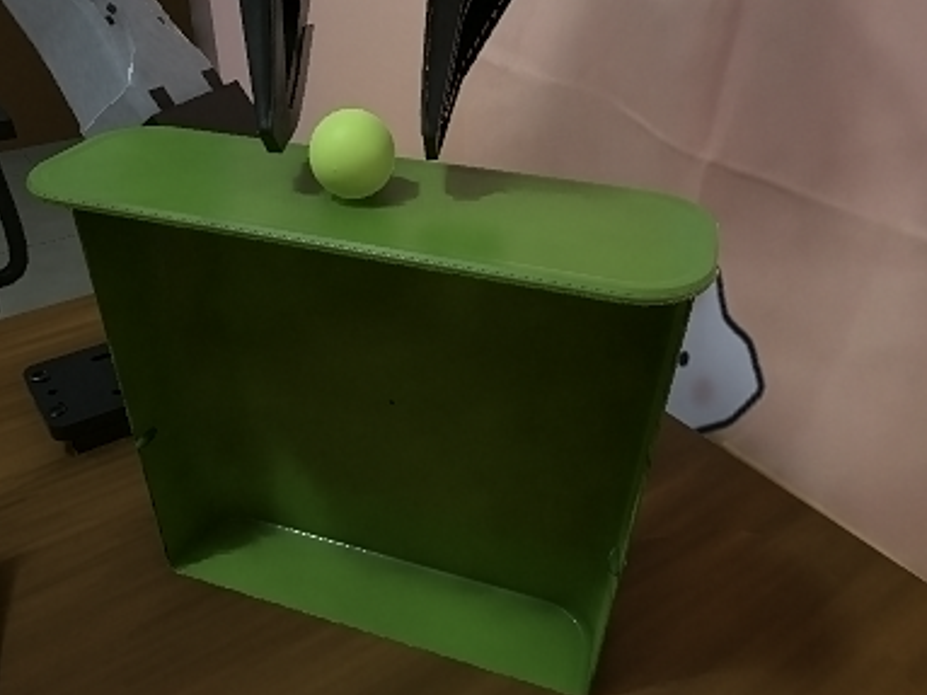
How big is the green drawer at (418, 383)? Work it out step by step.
Real span ≈ 20.7 cm
Endpoints: (92, 284), (653, 455)
Span in pixels = sqrt((653 - 92)^2 + (455 - 284)^2) = 586 px
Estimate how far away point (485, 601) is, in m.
0.344
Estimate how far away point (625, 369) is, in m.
0.260
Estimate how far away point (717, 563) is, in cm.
36.7
